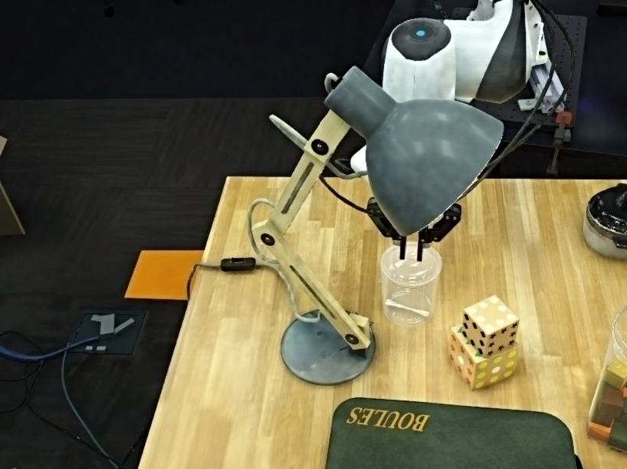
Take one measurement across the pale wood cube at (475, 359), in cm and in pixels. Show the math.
True span ≈ 9.9 cm
Edge pixels: (448, 351), (514, 372)
Span in the image = sqrt((514 - 448)^2 + (372 - 351)^2) = 69 px
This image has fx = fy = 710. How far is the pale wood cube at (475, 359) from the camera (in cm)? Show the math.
Distance from the camera = focal length * true span / span in the image = 710 * 9.9 / 69 = 101.9 cm
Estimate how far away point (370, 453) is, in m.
0.90
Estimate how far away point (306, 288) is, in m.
1.00
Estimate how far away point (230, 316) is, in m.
1.18
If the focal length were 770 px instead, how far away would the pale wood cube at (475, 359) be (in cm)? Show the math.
Distance from the camera = focal length * true span / span in the image = 770 * 9.9 / 69 = 110.5 cm
